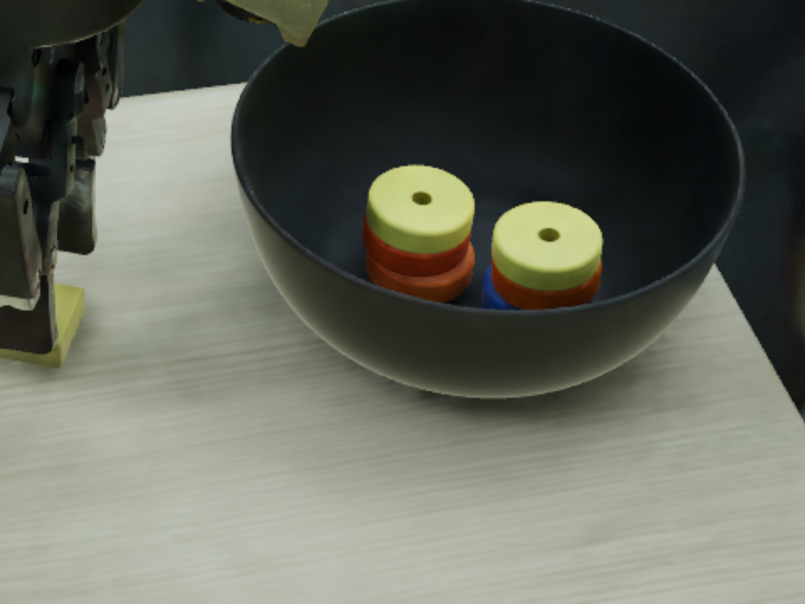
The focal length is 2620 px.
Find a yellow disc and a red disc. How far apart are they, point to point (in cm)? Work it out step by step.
Yellow disc: pixel (423, 207), depth: about 89.0 cm
Red disc: pixel (440, 260), depth: about 89.1 cm
Difference in the image plane: about 1.9 cm
Depth difference = 89.1 - 89.0 = 0.1 cm
Distance = sqrt(difference in the image plane^2 + depth difference^2) = sqrt(1.9^2 + 0.1^2) = 1.9 cm
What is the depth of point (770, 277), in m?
1.239
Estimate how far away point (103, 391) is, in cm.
86.9
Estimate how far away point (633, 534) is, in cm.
83.1
